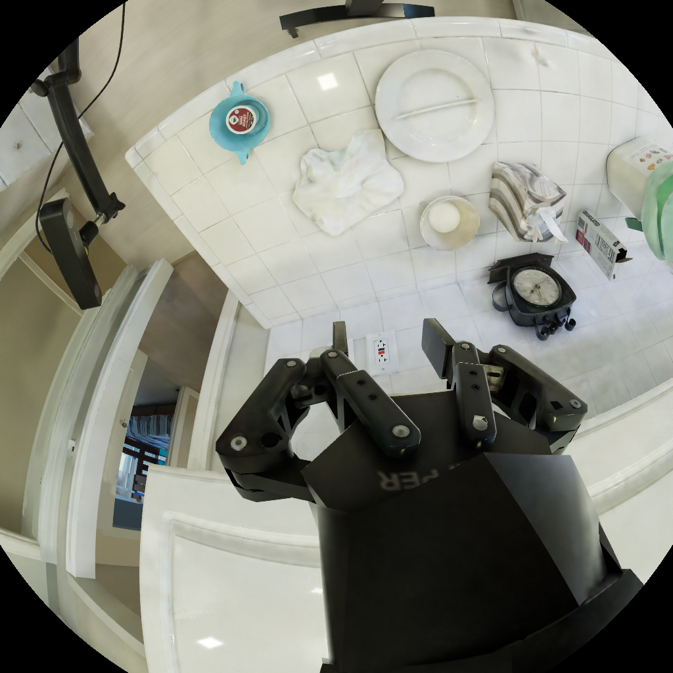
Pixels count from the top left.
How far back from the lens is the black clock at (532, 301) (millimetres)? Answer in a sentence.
The black clock at (532, 301) appears at a camera distance of 516 mm.

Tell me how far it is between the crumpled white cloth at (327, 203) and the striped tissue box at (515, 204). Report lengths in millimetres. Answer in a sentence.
From the crumpled white cloth at (327, 203) to the striped tissue box at (515, 204) it is 353 mm.

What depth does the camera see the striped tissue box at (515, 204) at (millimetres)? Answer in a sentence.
The camera depth at the striped tissue box at (515, 204) is 373 mm.

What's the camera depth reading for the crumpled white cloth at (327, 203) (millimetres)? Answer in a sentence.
The depth of the crumpled white cloth at (327, 203) is 479 mm.

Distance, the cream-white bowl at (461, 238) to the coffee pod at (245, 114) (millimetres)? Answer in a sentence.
The distance from the cream-white bowl at (461, 238) to the coffee pod at (245, 114) is 472 mm.

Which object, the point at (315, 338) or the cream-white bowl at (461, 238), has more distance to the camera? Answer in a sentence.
Of the two, the point at (315, 338) and the cream-white bowl at (461, 238), the farther is the point at (315, 338).

